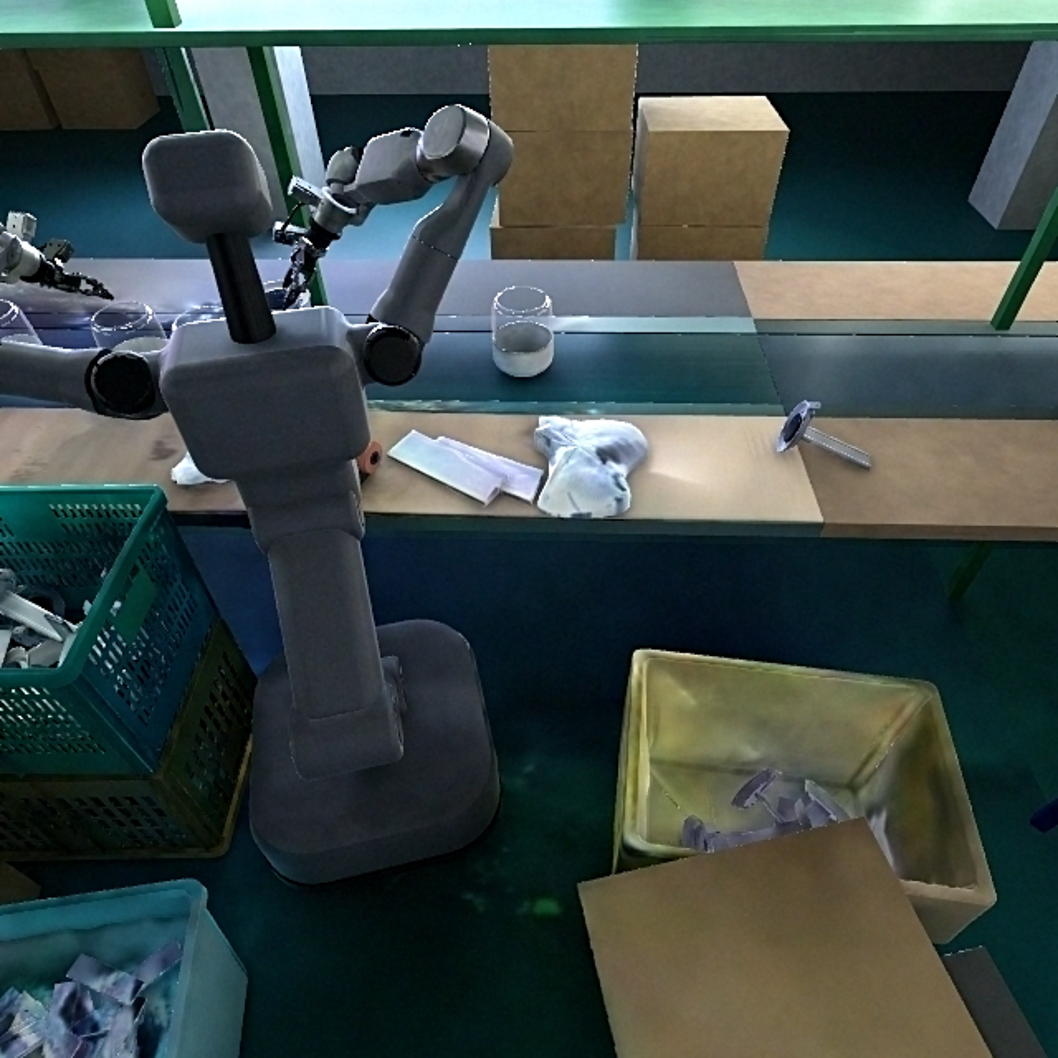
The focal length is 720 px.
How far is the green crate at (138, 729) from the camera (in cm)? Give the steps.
Real span ≈ 59.9 cm
Opposite edges: (109, 486), (109, 773)
Apparent span = 773 - 486 = 287 px
Depth = focal length * real span / apparent span = 720 * 59.9 / 287 = 150.3 cm
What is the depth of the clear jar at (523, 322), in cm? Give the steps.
Real span ≈ 24.3 cm
Opposite edges: (523, 286), (523, 376)
Apparent span = 376 - 286 = 90 px
Depth = focal length * real span / apparent span = 720 * 24.3 / 90 = 194.4 cm
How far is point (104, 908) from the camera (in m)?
1.33
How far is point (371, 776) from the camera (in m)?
1.64
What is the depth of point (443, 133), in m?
1.09
